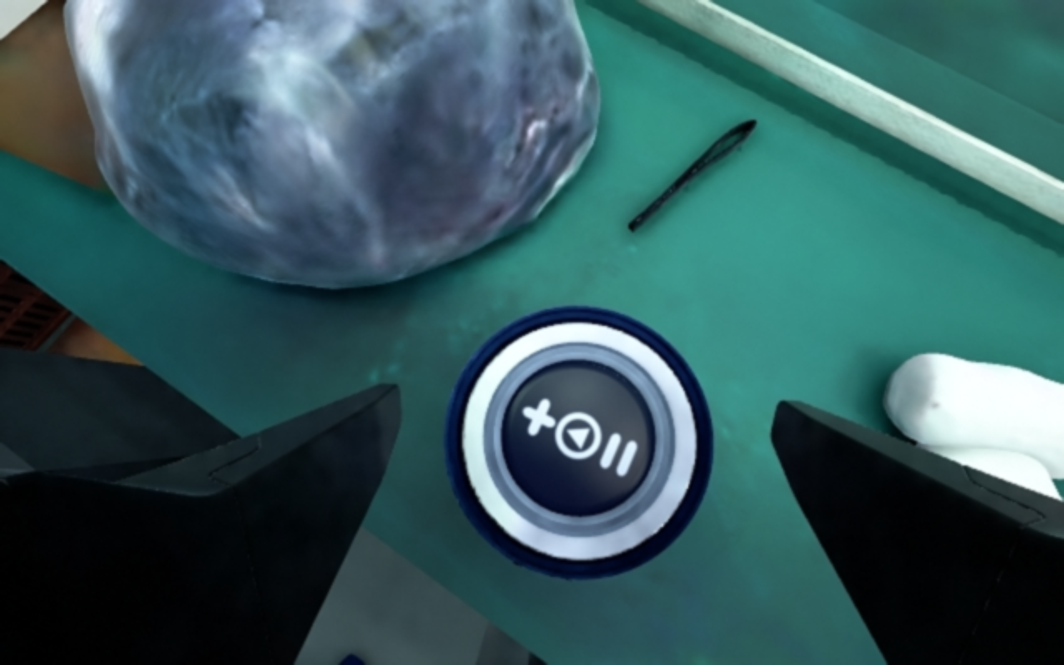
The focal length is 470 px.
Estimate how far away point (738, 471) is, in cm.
23.6
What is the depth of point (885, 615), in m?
0.076
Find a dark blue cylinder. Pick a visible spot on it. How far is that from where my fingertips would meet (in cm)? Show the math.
Where the fingertips would meet: pixel (585, 414), depth ≈ 11.1 cm
Dark blue cylinder: pixel (582, 388), depth ≈ 14.9 cm
Ahead = object depth - fingertip depth = 14.9 - 11.1 = 3.8 cm
Right of the fingertips ≈ 0.4 cm
Down from the fingertips ≈ -0.1 cm
Distance = √(ahead² + right² + down²) = √(3.8² + 0.4² + (-0.1)²) = 3.8 cm
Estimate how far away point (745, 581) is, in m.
0.227
